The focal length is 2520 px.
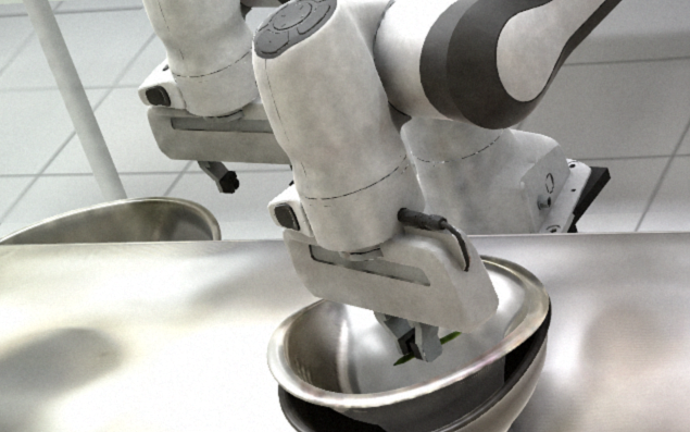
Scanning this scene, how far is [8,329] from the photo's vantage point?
7.809 ft

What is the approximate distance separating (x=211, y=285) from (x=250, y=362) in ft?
0.496

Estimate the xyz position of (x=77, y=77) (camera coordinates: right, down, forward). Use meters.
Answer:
(-0.395, -0.204, 3.726)

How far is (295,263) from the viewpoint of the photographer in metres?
1.987

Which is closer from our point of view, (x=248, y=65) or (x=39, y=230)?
(x=248, y=65)

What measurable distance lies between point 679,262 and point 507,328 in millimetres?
230

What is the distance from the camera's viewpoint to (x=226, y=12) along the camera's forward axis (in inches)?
94.19

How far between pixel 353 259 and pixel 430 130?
2.847ft

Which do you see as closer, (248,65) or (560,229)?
(248,65)

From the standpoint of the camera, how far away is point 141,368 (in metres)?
2.250

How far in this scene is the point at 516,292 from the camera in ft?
6.540

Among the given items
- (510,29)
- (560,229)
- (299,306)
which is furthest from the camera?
(560,229)

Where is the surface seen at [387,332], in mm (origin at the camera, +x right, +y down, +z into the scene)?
(33, 90, 1962)

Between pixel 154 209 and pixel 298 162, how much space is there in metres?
1.058

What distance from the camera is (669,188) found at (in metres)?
3.878

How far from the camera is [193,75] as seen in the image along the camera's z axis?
2.414 metres

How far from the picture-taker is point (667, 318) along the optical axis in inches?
81.55

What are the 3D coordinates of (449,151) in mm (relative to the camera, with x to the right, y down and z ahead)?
(114, -70, 2762)

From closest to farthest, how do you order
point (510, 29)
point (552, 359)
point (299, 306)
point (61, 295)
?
point (510, 29), point (552, 359), point (299, 306), point (61, 295)

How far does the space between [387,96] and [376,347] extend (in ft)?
0.822

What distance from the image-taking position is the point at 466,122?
1841 millimetres

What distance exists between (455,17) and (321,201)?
0.560 feet

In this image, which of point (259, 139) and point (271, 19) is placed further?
point (259, 139)
